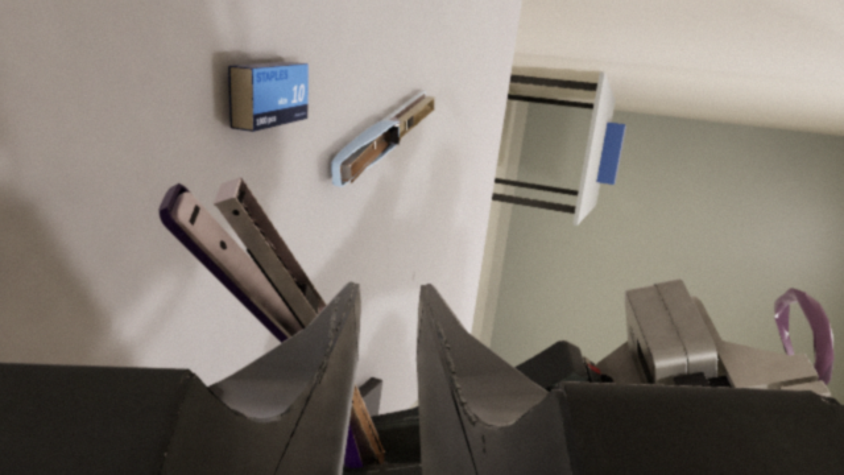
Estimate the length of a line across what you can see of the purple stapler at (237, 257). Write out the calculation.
Real size ≈ 2.5 cm
Endpoints: (217, 278), (272, 223)
Size in pixels = √((272 − 217)² + (278 − 223)²) = 78 px
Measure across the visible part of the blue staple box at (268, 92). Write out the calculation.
Real size ≈ 3.0 cm
Endpoints: (268, 63), (270, 127)
Size in pixels = √((270 − 268)² + (127 − 63)²) = 64 px
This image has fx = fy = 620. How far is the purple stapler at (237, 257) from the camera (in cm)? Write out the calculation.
Depth = focal length × real size / size in pixels = 620 × 2.5 / 78 = 19.9 cm
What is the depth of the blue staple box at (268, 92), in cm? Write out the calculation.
Depth = focal length × real size / size in pixels = 620 × 3.0 / 64 = 29.1 cm
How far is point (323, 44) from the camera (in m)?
0.361
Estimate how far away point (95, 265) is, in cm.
23.2
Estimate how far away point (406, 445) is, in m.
0.297
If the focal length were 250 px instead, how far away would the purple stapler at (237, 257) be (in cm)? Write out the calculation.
Depth = focal length × real size / size in pixels = 250 × 2.5 / 78 = 8.0 cm
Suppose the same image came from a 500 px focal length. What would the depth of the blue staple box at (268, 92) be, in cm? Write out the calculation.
Depth = focal length × real size / size in pixels = 500 × 3.0 / 64 = 23.4 cm
